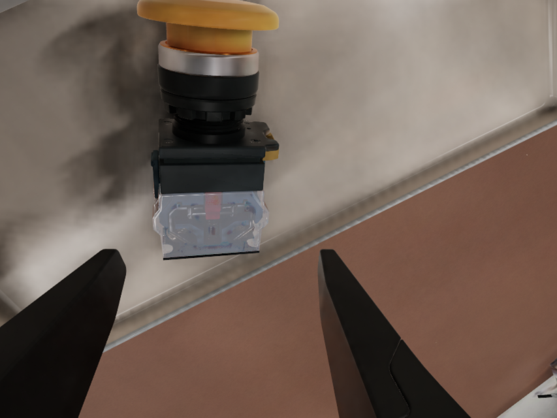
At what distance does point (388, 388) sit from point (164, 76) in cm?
9.4

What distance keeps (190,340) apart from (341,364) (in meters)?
0.323

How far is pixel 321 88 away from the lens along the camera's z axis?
0.486ft

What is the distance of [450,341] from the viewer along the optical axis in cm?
50.5

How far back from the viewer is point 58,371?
0.277 feet

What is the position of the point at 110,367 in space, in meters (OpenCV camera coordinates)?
(-0.156, 0.147, 0.362)

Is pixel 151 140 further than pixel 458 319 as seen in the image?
No

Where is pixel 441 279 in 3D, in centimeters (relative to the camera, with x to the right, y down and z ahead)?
(19.0, 8.2, 45.0)

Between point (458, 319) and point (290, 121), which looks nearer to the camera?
point (290, 121)

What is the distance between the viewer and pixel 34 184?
136mm

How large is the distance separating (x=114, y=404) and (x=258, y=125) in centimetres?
36.3

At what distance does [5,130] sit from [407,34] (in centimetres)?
14.5

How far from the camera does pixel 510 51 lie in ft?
0.532

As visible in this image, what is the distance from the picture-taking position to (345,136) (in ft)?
0.523

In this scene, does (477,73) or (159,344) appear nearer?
(477,73)

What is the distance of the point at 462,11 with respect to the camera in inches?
5.89

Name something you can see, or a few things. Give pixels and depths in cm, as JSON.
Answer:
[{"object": "yellow button", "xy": [196, 85], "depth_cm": 10.5}]

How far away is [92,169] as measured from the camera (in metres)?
0.139
